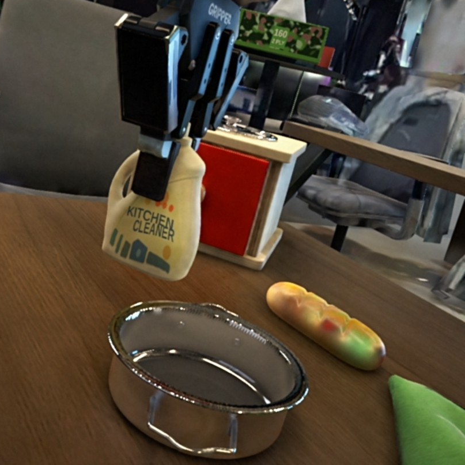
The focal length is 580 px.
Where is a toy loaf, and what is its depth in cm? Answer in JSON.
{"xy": [367, 355], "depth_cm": 36.7}
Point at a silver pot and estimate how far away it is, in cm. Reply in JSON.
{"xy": [233, 403], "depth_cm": 29.6}
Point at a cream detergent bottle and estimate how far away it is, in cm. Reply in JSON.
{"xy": [131, 225], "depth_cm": 35.0}
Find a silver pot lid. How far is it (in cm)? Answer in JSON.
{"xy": [226, 127], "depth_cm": 56.3}
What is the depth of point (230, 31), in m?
0.34
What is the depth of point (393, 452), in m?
0.29
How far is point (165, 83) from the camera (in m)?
0.29
